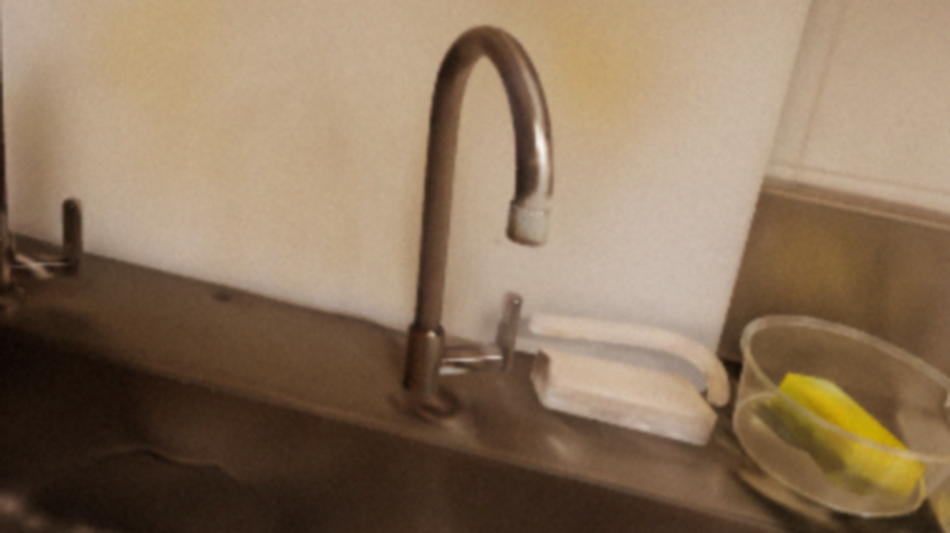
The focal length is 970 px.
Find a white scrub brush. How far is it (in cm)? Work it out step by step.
Location: (620, 397)
Opposite edges: (538, 352), (727, 399)
Span in the image = √((727 - 538)² + (399 - 352)²) = 195 px
Physical span ≈ 12.7 cm
Depth = focal length · physical span / span in the image = 970 · 12.7 / 195 = 63.2 cm
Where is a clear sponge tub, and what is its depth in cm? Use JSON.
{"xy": [766, 420], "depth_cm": 58.1}
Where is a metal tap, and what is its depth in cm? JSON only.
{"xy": [425, 349], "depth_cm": 62.5}
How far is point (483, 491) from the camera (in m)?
0.610
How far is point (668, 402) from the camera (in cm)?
63.6
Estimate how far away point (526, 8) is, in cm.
64.3
